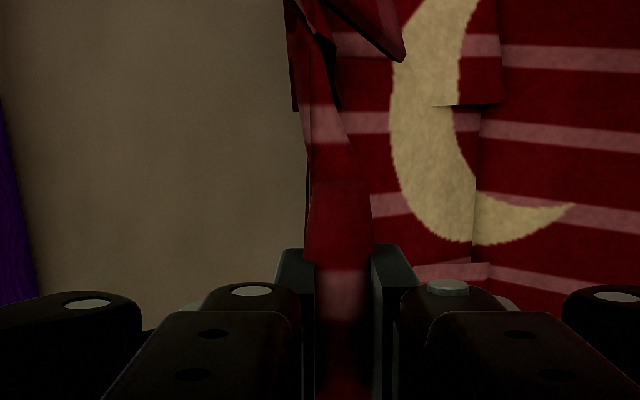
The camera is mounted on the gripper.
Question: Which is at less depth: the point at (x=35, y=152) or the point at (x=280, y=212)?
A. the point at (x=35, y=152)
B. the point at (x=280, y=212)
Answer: B.

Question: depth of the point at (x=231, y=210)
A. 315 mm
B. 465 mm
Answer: A.

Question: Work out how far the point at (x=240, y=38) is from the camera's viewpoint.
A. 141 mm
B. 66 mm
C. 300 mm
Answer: C.

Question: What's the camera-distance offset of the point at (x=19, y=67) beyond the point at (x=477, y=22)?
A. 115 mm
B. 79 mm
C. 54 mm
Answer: A.

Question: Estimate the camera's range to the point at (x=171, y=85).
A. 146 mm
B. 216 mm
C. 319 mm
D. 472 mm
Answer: C.

